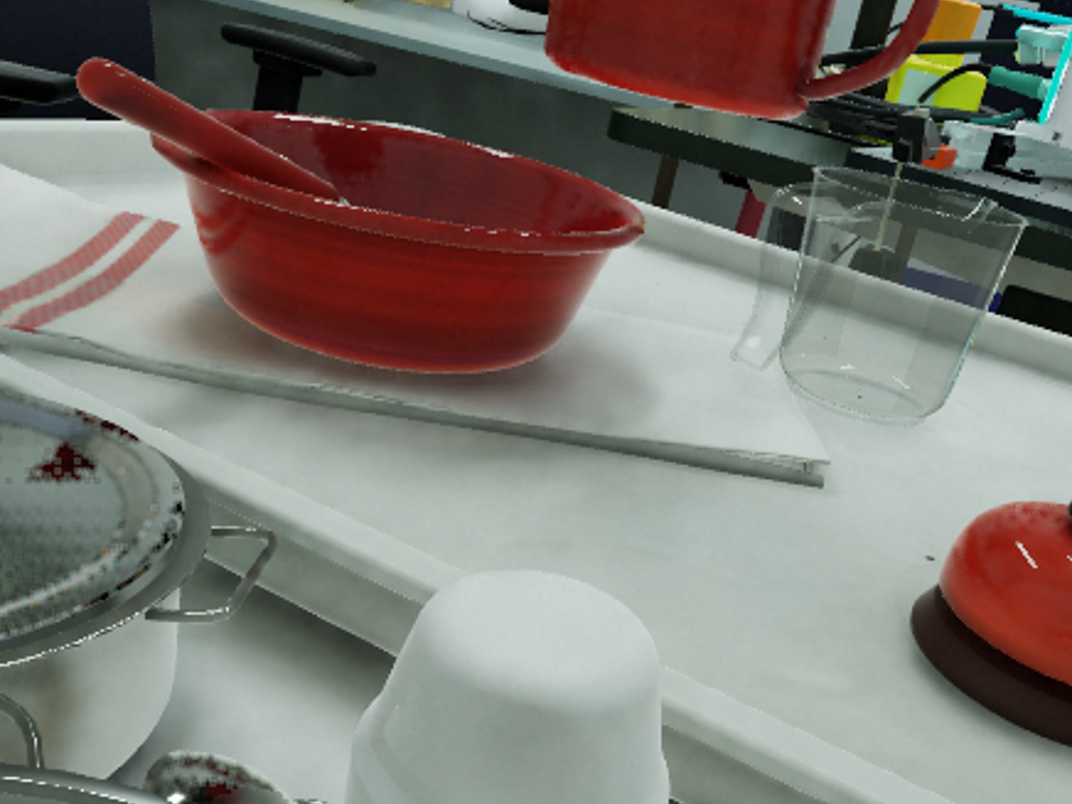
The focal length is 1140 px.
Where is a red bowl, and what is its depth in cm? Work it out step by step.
Location: (500, 239)
Opposite edges: (189, 207), (592, 288)
Apparent size = sqrt((592 - 189)**2 + (288 - 207)**2) = 411 px
Physical size ~ 12.7 cm
Distance = focal length * physical size / apparent size = 1140 * 12.7 / 411 = 35.2 cm
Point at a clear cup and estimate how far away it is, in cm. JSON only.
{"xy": [903, 274], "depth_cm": 40.4}
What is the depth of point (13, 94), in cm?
122.9
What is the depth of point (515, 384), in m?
0.380
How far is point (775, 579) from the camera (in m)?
0.299
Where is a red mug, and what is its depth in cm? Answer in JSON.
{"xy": [709, 20], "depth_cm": 29.5}
